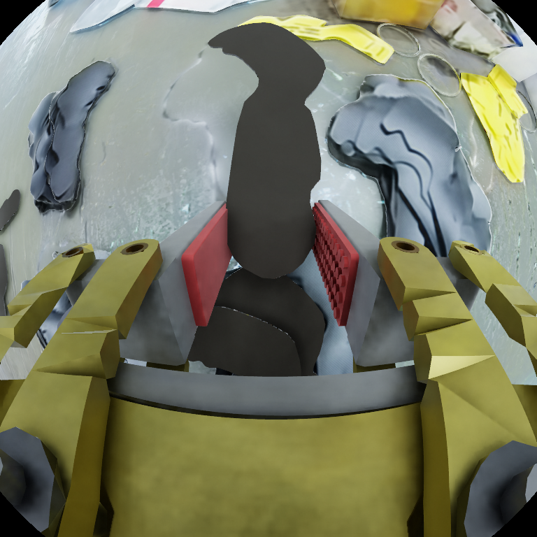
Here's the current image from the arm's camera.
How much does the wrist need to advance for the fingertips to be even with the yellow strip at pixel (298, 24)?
136 mm
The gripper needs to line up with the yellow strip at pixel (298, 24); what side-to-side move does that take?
right 24 mm
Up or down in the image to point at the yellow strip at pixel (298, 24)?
up
